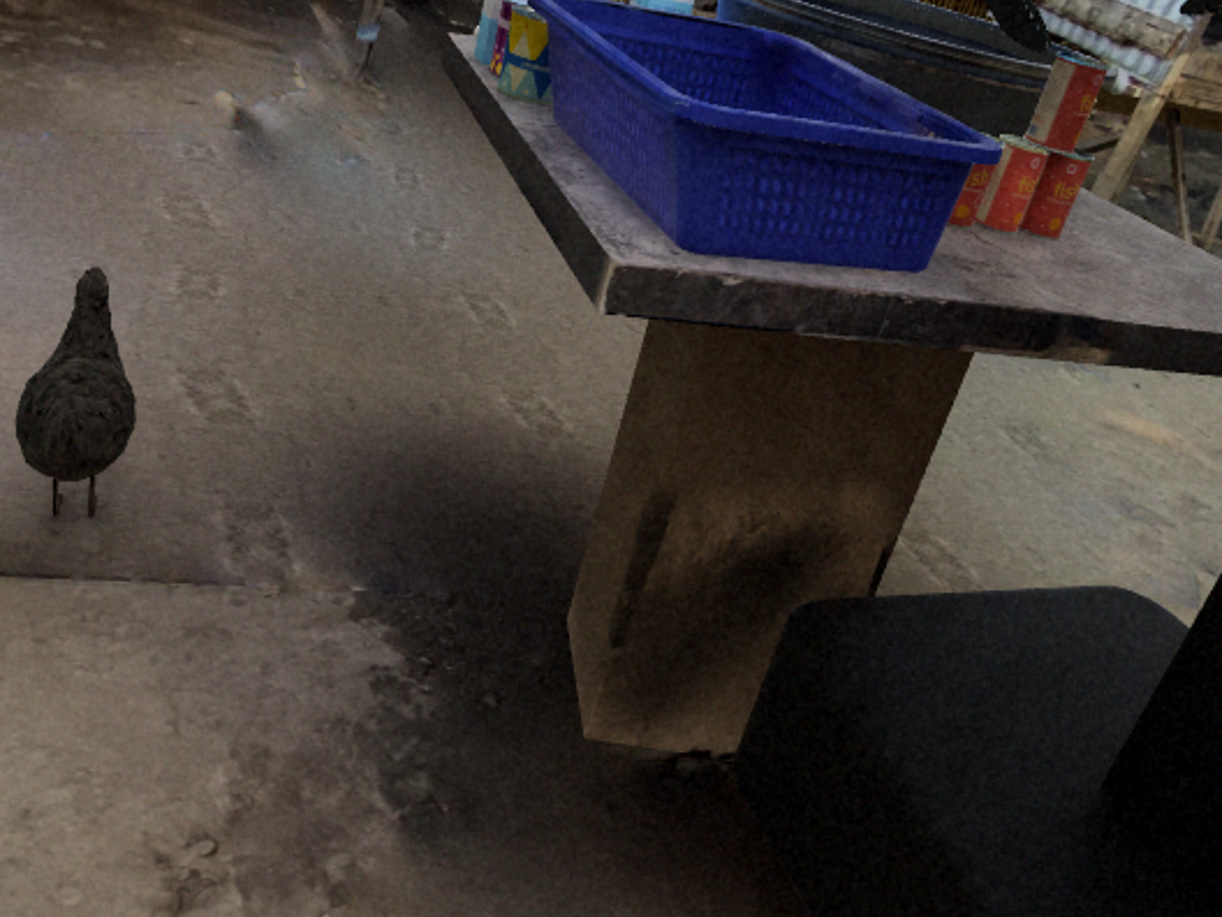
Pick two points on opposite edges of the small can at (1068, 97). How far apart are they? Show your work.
Physical size: about 9.0 cm
Endpoints: (1048, 150), (1084, 58)
Size in the image = sqrt((1084 - 1048)^2 + (150 - 58)^2) = 99 px
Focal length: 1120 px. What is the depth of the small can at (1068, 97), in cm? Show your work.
Depth = focal length * physical size / size in the image = 1120 * 9.0 / 99 = 101.8 cm
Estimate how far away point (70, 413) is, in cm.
131.5
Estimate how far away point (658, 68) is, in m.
1.147
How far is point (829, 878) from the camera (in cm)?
112.8
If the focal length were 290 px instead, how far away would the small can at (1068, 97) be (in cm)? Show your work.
Depth = focal length * physical size / size in the image = 290 * 9.0 / 99 = 26.4 cm
